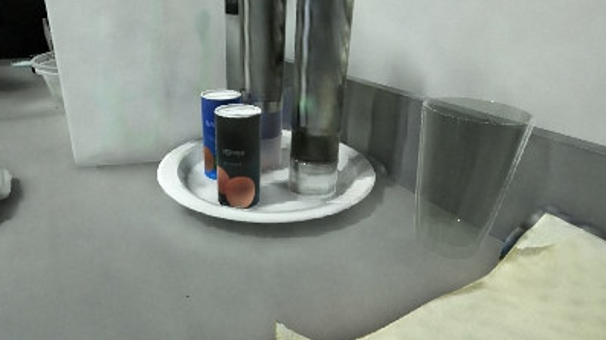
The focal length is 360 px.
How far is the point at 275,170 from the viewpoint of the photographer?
0.420m

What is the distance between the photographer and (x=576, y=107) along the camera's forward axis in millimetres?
271

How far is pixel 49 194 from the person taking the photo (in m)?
0.344

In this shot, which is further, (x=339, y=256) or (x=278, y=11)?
(x=278, y=11)

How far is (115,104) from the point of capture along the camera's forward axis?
38.3 centimetres

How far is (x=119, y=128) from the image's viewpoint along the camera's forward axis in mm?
395

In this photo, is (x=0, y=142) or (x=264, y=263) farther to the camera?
(x=0, y=142)

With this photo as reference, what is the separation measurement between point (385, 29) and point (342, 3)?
0.130 meters

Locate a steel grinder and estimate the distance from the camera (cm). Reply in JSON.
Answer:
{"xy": [255, 31], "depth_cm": 35.1}

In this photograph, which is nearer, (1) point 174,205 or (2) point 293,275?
(2) point 293,275

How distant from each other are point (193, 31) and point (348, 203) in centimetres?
26.0

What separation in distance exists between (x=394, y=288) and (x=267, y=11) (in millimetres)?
270

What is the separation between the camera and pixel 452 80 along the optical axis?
0.347 meters

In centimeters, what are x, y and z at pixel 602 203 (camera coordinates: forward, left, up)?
(25.6, -20.1, -2.2)

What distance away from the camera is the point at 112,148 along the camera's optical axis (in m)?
0.402

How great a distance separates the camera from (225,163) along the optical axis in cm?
31.8

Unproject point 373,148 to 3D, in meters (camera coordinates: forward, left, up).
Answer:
(0.430, -0.081, 0.027)

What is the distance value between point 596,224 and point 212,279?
10.53 inches

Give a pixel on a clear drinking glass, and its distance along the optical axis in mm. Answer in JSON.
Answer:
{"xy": [463, 183], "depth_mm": 260}
